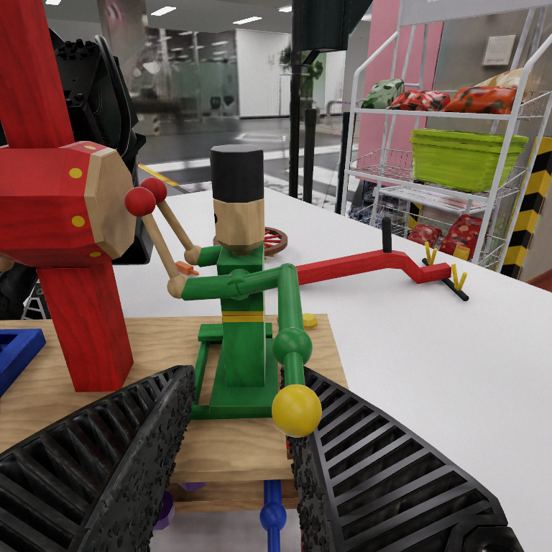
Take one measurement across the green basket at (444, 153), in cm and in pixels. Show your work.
Actual size: about 21.3 cm
Edges: (452, 188), (458, 130)
Size in the image = sqrt((458 - 452)^2 + (188 - 130)^2) = 58 px
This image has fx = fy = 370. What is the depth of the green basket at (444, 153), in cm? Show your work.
Depth = focal length * actual size / size in the image = 370 * 21.3 / 58 = 135.9 cm
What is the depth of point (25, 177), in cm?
9.4
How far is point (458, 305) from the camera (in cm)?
39.4
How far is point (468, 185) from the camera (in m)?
1.403
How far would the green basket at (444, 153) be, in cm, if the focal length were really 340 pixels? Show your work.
Depth = focal length * actual size / size in the image = 340 * 21.3 / 58 = 124.9 cm
